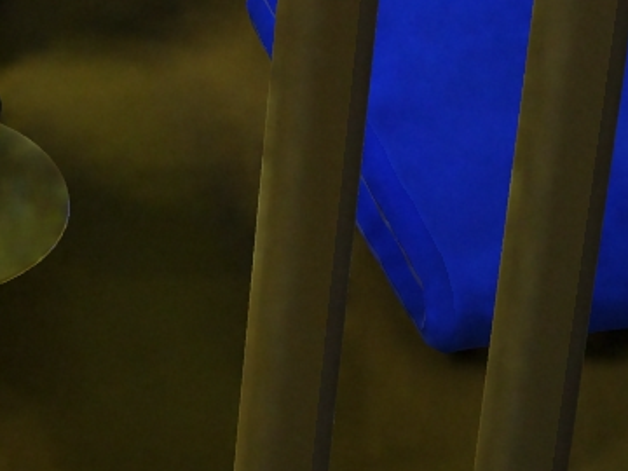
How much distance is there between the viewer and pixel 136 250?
114.5cm

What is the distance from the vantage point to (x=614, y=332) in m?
1.13

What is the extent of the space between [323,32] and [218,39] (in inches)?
12.60

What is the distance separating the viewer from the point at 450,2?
118.8 cm

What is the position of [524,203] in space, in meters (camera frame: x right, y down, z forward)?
(0.039, -0.006, 0.935)

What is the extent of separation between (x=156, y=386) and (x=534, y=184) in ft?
0.65

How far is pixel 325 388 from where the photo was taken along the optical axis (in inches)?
37.23

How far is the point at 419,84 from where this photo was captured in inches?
45.70

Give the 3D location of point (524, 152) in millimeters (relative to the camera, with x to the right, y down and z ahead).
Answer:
(38, -15, 930)

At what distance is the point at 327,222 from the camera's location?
0.92 metres

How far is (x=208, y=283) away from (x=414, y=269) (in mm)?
50

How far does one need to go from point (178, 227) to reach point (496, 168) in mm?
74

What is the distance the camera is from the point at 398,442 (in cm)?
109.9

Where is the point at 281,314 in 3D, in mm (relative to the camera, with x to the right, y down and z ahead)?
(-6, 15, 931)

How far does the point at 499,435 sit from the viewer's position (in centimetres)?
96.8

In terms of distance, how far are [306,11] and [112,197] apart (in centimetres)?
27.6

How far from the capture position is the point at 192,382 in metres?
1.11

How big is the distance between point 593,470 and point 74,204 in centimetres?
14.2
